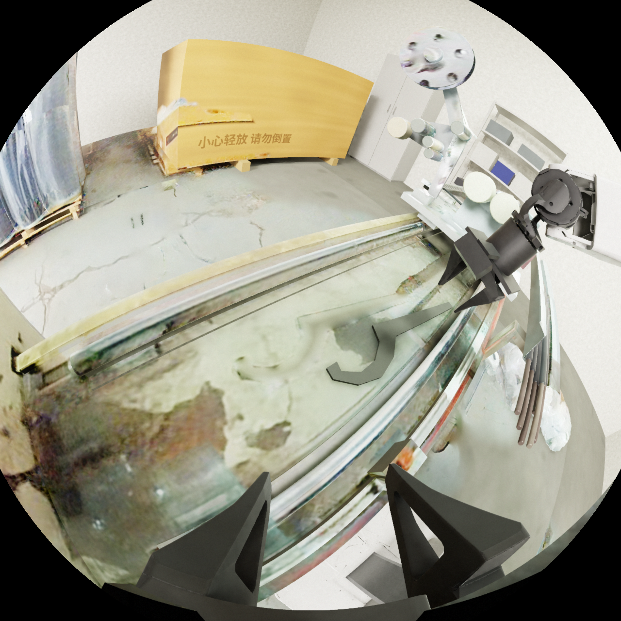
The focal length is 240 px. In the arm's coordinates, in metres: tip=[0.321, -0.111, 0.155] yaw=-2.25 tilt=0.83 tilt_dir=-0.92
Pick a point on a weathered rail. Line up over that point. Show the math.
Weathered rail: pixel (301, 551)
Where the gripper would land: (283, 470)
Offset right in the image ≈ 0.018 m
Offset up in the image ≈ -0.094 m
Image right, in the arm's axes = (cos(yaw), sin(yaw)) = (cos(-2.25), sin(-2.25)) = (-0.628, -0.778)
Image up, in the arm's axes = (-sin(yaw), cos(yaw)) = (0.778, -0.628)
Move = offset right * image right + offset up * image up = 0.018 * (-0.628, -0.778) + (-0.094) * (0.778, -0.628) = (-0.084, 0.045) m
New position = tip + move = (0.321, -0.111) + (-0.084, 0.045) = (0.237, -0.066) m
Length of the move = sqrt((-0.084)^2 + 0.045^2) = 0.095 m
Lined up before moving (within 0.02 m)? 0.095 >= 0.02, so no
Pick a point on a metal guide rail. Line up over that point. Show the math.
Metal guide rail: pixel (321, 460)
Where the gripper would land: (283, 470)
Offset right in the image ≈ 0.042 m
Offset up in the image ≈ 0.013 m
Image right, in the arm's axes = (cos(yaw), sin(yaw)) = (cos(-2.25), sin(-2.25)) = (-0.628, -0.778)
Image up, in the arm's axes = (-sin(yaw), cos(yaw)) = (0.778, -0.628)
Move = offset right * image right + offset up * image up = 0.042 * (-0.628, -0.778) + 0.013 * (0.778, -0.628) = (-0.016, -0.041) m
New position = tip + move = (0.321, -0.111) + (-0.016, -0.041) = (0.305, -0.152) m
Length of the move = sqrt((-0.016)^2 + (-0.041)^2) = 0.044 m
Lined up before moving (within 0.02 m)? 0.044 >= 0.02, so no
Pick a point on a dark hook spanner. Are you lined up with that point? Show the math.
Dark hook spanner: pixel (387, 339)
Where the gripper would land: (283, 470)
Offset right in the image ≈ 0.149 m
Offset up in the image ≈ 0.183 m
Image right, in the arm's axes = (cos(yaw), sin(yaw)) = (cos(-2.25), sin(-2.25)) = (-0.628, -0.778)
Image up, in the arm's axes = (-sin(yaw), cos(yaw)) = (0.778, -0.628)
Move = offset right * image right + offset up * image up = 0.149 * (-0.628, -0.778) + 0.183 * (0.778, -0.628) = (0.049, -0.231) m
New position = tip + move = (0.321, -0.111) + (0.049, -0.231) = (0.370, -0.342) m
Length of the move = sqrt(0.049^2 + (-0.231)^2) = 0.236 m
Lined up (within 0.02 m)? 0.236 >= 0.02, so no
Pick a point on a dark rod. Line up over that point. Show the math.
Dark rod: pixel (540, 383)
Where the gripper would land: (283, 470)
Offset right in the image ≈ 0.395 m
Offset up in the image ≈ 0.063 m
Image right, in the arm's axes = (cos(yaw), sin(yaw)) = (cos(-2.25), sin(-2.25)) = (-0.628, -0.778)
Image up, in the arm's axes = (-sin(yaw), cos(yaw)) = (0.778, -0.628)
Move = offset right * image right + offset up * image up = 0.395 * (-0.628, -0.778) + 0.063 * (0.778, -0.628) = (-0.199, -0.347) m
New position = tip + move = (0.321, -0.111) + (-0.199, -0.347) = (0.122, -0.458) m
Length of the move = sqrt((-0.199)^2 + (-0.347)^2) = 0.400 m
Lined up before moving (within 0.02 m)? 0.400 >= 0.02, so no
